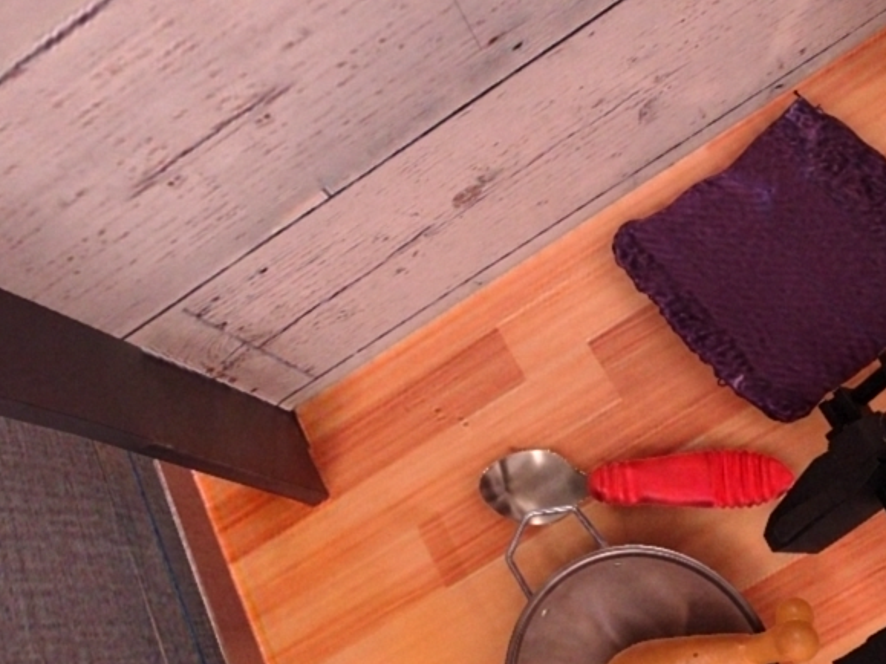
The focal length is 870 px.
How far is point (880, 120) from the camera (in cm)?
36.9
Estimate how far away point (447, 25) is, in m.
0.26
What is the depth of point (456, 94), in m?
0.28
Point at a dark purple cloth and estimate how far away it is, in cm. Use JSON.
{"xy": [824, 248], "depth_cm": 35.1}
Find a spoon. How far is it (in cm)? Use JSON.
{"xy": [537, 473], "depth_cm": 37.3}
